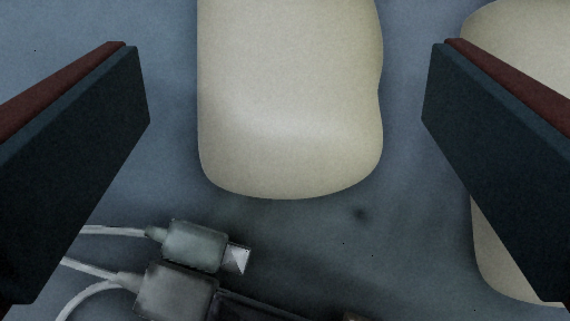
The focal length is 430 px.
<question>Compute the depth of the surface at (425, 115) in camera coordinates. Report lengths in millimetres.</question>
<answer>104mm.</answer>
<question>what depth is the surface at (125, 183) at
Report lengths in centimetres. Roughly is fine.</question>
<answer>14cm.</answer>
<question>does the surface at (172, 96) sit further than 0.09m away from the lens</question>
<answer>Yes.</answer>
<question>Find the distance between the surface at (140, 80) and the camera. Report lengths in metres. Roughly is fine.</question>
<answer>0.10m.</answer>
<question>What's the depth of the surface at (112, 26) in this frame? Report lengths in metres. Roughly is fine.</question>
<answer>0.15m.</answer>
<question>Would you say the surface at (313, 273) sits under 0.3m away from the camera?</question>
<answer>Yes.</answer>
